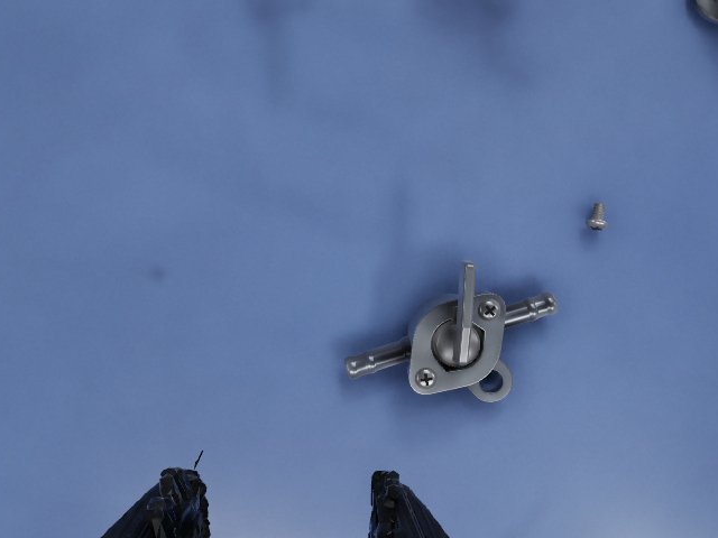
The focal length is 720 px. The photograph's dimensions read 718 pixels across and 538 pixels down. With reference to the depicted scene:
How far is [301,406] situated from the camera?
19.2 centimetres

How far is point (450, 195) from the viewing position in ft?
0.615

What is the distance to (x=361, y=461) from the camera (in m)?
0.195

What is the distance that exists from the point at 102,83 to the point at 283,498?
0.119 meters

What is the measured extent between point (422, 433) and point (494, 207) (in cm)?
6.3

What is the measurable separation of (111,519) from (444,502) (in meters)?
0.091

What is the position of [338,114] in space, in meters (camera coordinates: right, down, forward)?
(-0.005, -0.039, 0.184)

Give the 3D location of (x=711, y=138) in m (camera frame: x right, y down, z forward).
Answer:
(0.090, -0.034, 0.189)

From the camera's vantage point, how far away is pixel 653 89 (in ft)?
0.613

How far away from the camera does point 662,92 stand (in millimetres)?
187

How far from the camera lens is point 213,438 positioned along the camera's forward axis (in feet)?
0.630

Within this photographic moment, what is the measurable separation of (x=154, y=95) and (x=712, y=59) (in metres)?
0.142

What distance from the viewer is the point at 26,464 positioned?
0.191m

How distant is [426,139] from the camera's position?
0.609 ft

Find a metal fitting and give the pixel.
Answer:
[445, 326]
